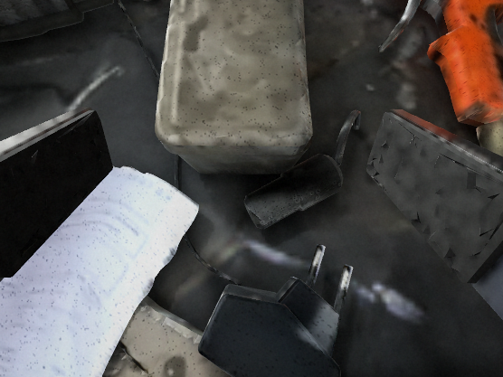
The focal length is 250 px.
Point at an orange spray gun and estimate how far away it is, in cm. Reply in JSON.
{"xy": [472, 42], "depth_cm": 16.1}
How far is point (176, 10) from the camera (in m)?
0.126
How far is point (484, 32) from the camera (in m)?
0.162
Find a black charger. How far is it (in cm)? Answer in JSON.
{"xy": [304, 341], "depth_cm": 10.9}
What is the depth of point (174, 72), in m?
0.116
